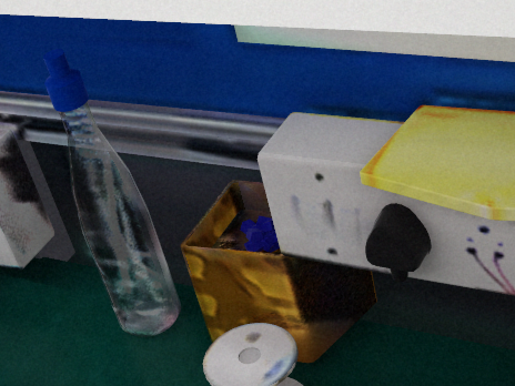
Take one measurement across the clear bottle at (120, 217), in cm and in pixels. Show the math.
Actual span ~ 5.4 cm
Endpoints: (83, 233), (147, 207)
Apparent span = sqrt((147 - 83)**2 + (233 - 207)**2) = 69 px
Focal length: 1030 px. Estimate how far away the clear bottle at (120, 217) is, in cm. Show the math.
Distance = focal length * actual span / apparent span = 1030 * 5.4 / 69 = 80.6 cm
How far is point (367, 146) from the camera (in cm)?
65.0
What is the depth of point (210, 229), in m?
0.793
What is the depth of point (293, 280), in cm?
74.1
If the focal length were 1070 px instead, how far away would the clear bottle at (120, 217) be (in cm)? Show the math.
Distance = focal length * actual span / apparent span = 1070 * 5.4 / 69 = 83.7 cm
